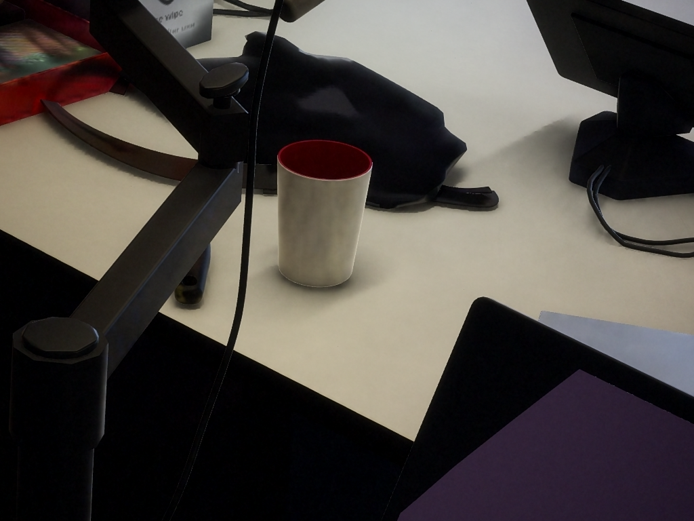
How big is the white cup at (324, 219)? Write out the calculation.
Actual size: about 13.2 cm
Edge pixels: (324, 140), (324, 286)
Apparent size = 286 - 140 = 146 px
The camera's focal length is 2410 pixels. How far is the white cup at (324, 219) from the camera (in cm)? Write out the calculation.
Distance = focal length * actual size / apparent size = 2410 * 13.2 / 146 = 217.9 cm
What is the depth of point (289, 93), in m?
2.41
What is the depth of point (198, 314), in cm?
207.5
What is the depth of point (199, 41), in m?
2.62
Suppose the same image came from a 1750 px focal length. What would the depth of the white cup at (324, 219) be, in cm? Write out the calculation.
Distance = focal length * actual size / apparent size = 1750 * 13.2 / 146 = 158.2 cm
